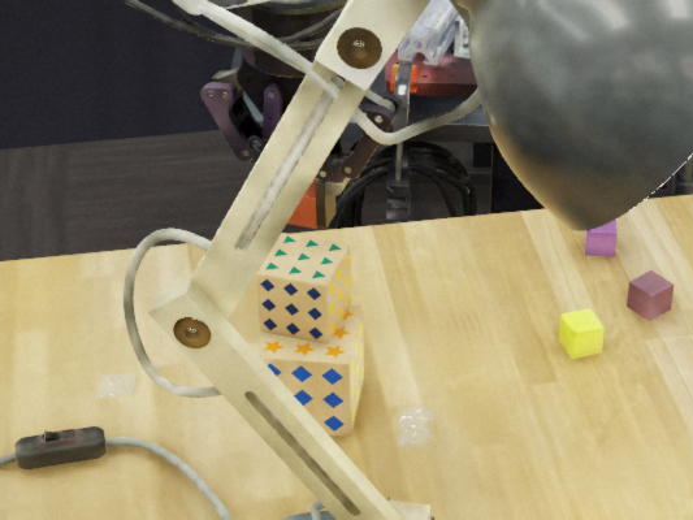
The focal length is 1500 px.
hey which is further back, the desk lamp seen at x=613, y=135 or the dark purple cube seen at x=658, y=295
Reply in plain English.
The dark purple cube is more distant.
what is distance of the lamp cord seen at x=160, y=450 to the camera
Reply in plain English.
That's 107.5 cm.
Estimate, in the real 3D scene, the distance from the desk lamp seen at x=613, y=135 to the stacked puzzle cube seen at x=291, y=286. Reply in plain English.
About 46.2 cm.
